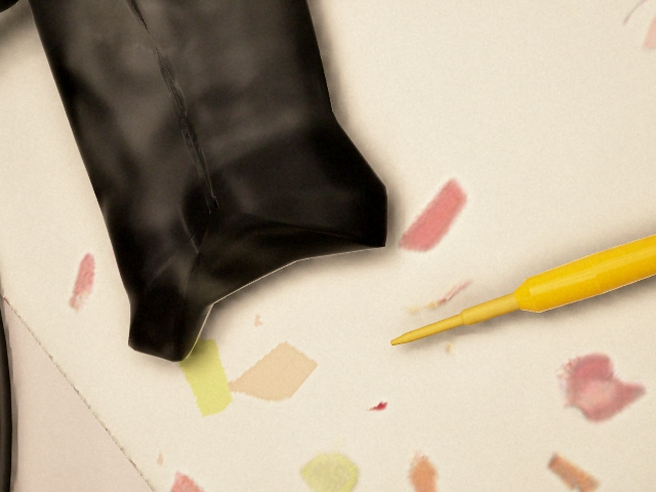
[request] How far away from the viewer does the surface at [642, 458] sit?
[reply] ~0.263 m.
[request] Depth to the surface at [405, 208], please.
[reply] ~0.293 m.
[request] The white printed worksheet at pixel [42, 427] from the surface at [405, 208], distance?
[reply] ~0.152 m.
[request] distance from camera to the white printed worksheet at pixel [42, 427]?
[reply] ~0.327 m.
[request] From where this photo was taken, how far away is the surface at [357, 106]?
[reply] ~0.302 m.
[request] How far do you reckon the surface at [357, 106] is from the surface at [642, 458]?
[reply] ~0.142 m.
